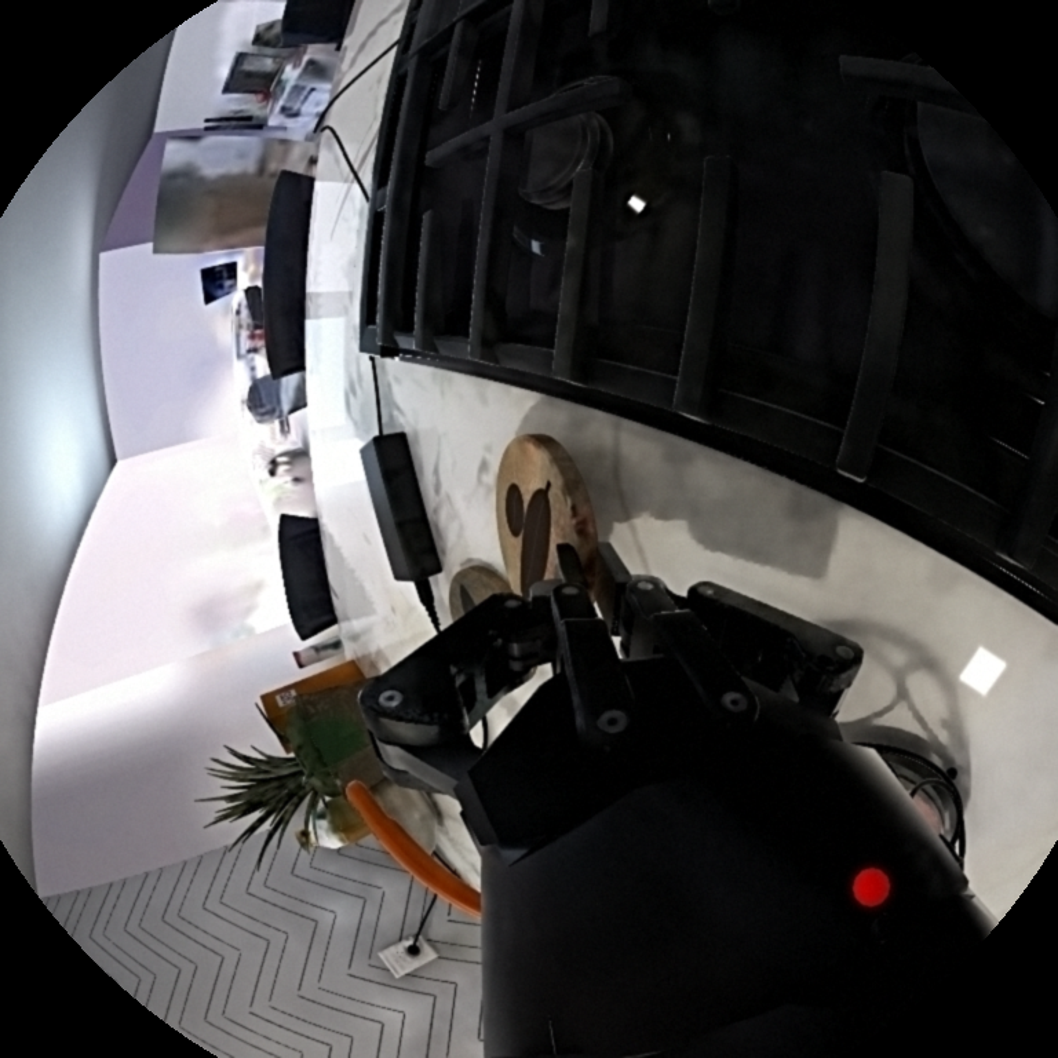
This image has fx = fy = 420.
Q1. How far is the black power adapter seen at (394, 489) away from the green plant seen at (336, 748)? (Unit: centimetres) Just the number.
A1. 40.6

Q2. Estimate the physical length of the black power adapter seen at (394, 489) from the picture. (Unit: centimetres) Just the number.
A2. 12.4

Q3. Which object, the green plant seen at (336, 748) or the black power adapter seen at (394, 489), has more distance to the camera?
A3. green plant

